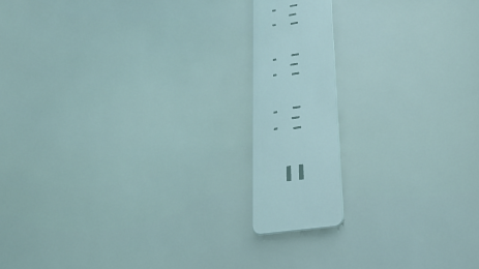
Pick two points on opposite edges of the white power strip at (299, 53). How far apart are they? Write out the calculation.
Real span: about 6.4 cm
Edges: (252, 56), (335, 52)
Span in pixels = sqrt((335 - 252)^2 + (56 - 52)^2) = 83 px
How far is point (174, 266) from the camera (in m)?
0.488
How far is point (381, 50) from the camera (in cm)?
51.6
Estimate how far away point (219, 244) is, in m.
0.486
